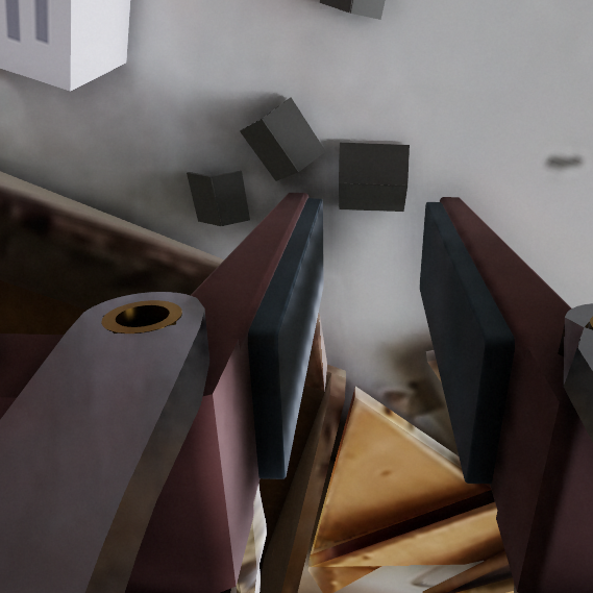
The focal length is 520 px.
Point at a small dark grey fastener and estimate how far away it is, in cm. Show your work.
Position in the image: (367, 170)
Edge pixels: (338, 175), (408, 178)
Size in the image = sqrt((408 - 338)^2 + (178 - 175)^2) = 70 px
Actual size ≈ 1.4 cm
Depth = focal length * actual size / size in the image = 520 * 1.4 / 70 = 10.4 cm
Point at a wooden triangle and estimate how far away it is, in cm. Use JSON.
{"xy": [380, 493], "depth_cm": 15.6}
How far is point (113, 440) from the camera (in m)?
0.028
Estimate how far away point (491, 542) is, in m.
0.167
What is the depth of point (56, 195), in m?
0.108
